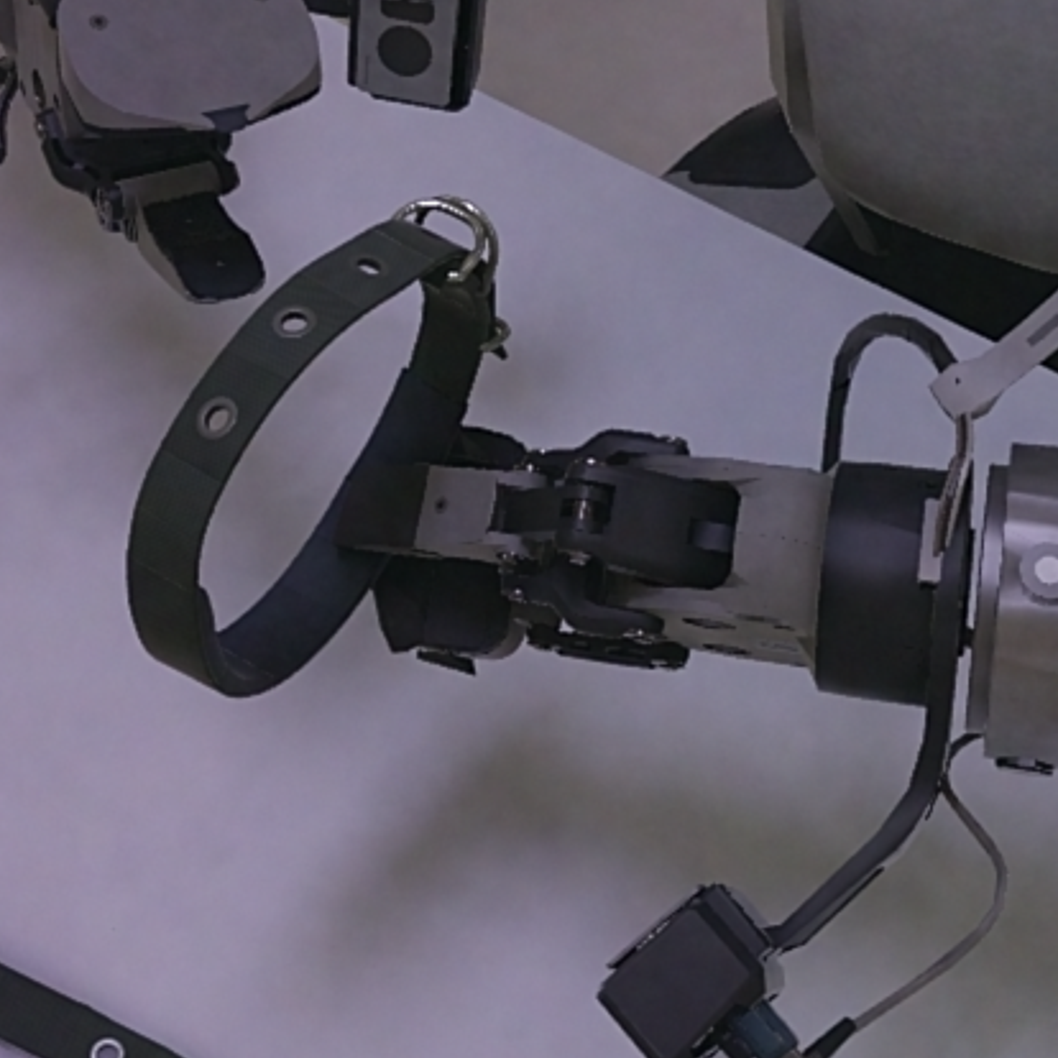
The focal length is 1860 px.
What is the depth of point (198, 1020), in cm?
55.3
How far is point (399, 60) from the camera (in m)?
0.552
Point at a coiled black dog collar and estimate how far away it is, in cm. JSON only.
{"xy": [440, 389], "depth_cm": 48.4}
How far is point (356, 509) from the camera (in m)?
0.478
